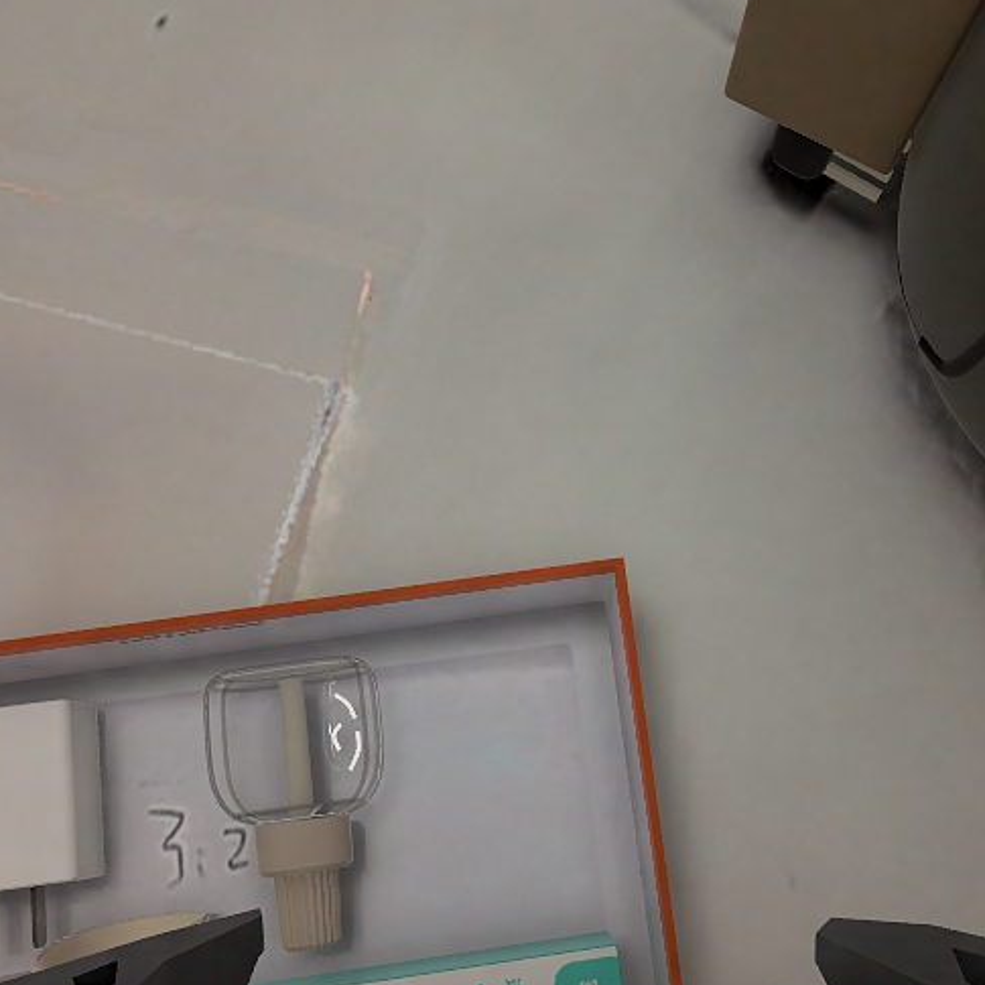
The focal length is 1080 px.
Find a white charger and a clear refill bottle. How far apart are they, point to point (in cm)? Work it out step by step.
White charger: at (13, 786), depth ≈ 28.3 cm
Clear refill bottle: at (305, 724), depth ≈ 28.3 cm
Difference in the image plane ≈ 7.8 cm
Depth difference = 28.3 - 28.3 = 0.0 cm
Total distance = √(difference in the image plane² + depth difference²) = √(7.8² + 0.0²) = 7.8 cm
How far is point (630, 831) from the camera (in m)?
0.308
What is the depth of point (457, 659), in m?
0.316
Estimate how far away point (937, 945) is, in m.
0.101
